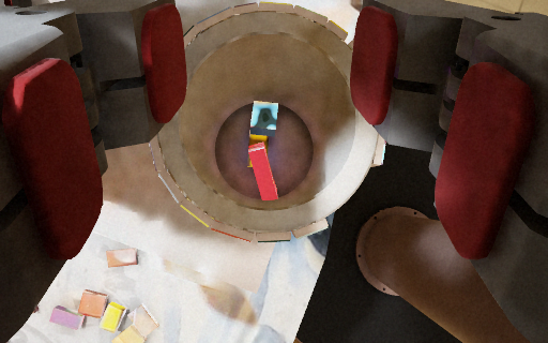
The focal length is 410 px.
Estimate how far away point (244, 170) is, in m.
0.304
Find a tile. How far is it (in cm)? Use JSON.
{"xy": [88, 306], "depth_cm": 30.4}
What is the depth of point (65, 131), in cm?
6.5
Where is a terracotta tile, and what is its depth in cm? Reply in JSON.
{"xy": [125, 258], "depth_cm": 30.7}
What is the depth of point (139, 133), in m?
0.110
